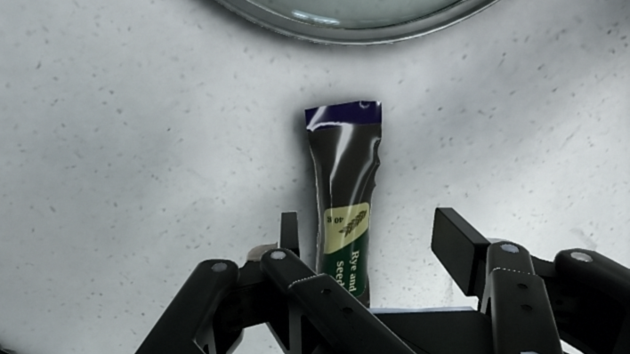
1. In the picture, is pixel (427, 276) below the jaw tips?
yes
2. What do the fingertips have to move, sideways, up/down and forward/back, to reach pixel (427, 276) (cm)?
right 6.9 cm, then down 7.8 cm, then forward 7.9 cm
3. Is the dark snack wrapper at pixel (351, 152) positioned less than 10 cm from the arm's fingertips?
yes
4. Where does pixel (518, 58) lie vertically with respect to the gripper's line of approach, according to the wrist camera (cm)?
up 7.2 cm
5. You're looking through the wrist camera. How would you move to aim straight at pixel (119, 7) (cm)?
left 12.8 cm, then up 9.8 cm
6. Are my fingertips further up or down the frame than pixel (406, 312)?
up
